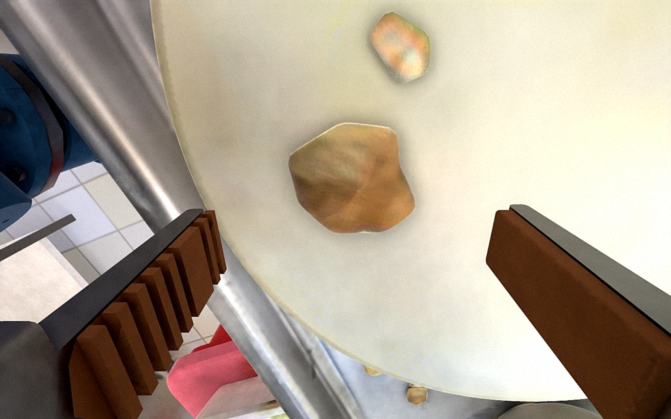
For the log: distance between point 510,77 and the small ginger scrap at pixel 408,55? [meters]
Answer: 0.042 m.
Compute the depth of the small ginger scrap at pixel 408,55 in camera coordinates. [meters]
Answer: 0.103 m.
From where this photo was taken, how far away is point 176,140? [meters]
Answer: 0.197 m.
